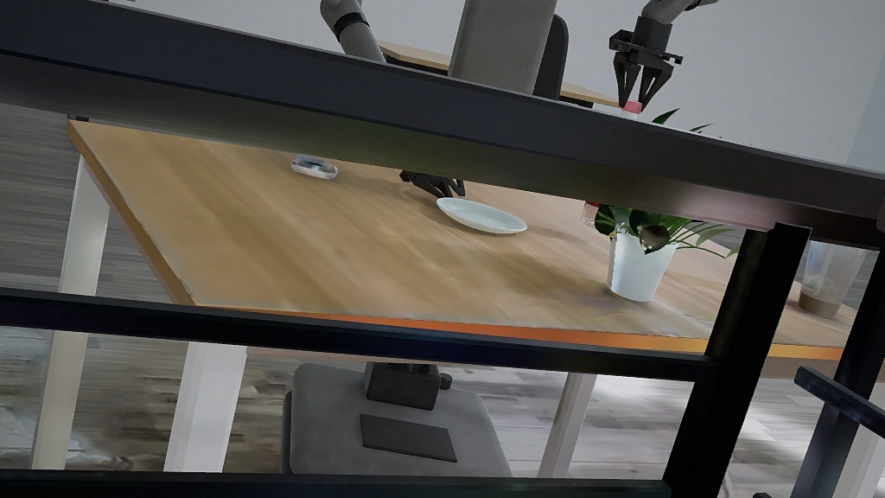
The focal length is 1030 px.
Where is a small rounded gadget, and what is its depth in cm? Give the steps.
Position in the image: (321, 167)
Edge pixels: (292, 161), (337, 173)
Apparent size = √((337 − 292)² + (173 − 161)²) = 47 px
Actual size ≈ 7.7 cm
Distance = focal length × actual size ÷ apparent size = 1030 × 7.7 ÷ 47 = 168.7 cm
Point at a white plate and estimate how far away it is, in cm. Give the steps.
Position in the image: (513, 224)
Edge pixels: (436, 203), (525, 229)
Apparent size = √((525 − 436)² + (229 − 203)²) = 93 px
Actual size ≈ 14.7 cm
Distance = focal length × actual size ÷ apparent size = 1030 × 14.7 ÷ 93 = 162.8 cm
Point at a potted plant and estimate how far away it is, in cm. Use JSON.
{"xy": [631, 235], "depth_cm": 139.3}
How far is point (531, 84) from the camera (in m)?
2.061
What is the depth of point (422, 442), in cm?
216.4
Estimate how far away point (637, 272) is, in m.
1.407
